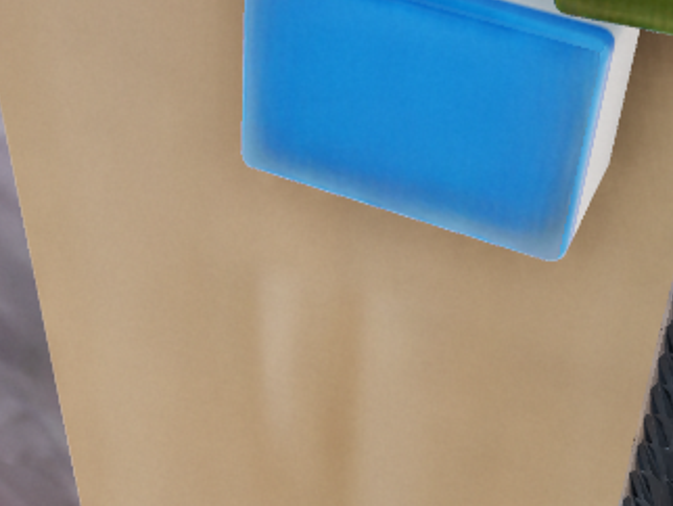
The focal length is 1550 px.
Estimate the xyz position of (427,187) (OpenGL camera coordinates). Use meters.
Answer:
(0.011, 0.008, -0.187)

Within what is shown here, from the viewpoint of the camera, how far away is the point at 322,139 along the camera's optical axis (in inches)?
7.43

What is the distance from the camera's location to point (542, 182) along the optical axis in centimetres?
18.0

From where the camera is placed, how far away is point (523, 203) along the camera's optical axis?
7.18 inches

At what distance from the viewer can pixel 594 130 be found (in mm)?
176

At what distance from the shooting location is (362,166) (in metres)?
0.19

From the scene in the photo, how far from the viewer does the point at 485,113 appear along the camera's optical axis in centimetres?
17.7

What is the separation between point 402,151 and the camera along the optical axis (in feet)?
0.61

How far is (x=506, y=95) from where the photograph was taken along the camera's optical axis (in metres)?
0.17

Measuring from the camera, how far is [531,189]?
7.11 inches

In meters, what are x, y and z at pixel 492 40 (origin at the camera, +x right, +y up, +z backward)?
(0.017, 0.023, -0.170)
